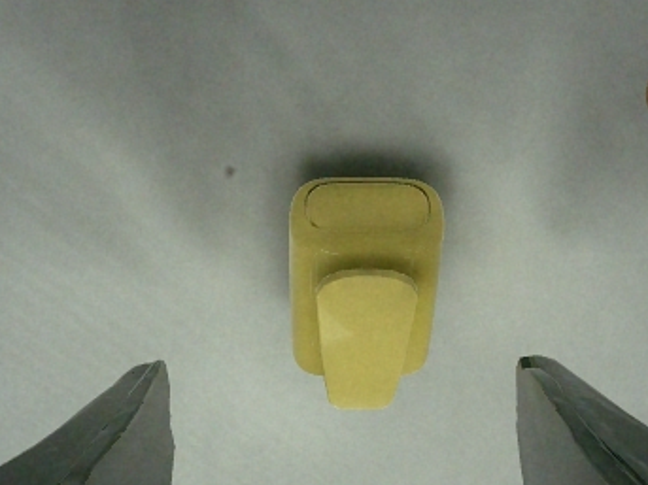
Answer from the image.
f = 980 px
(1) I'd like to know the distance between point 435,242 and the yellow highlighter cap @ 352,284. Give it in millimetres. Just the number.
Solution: 14
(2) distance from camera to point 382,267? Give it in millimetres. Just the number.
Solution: 144
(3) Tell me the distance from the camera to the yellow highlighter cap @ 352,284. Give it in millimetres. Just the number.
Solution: 142
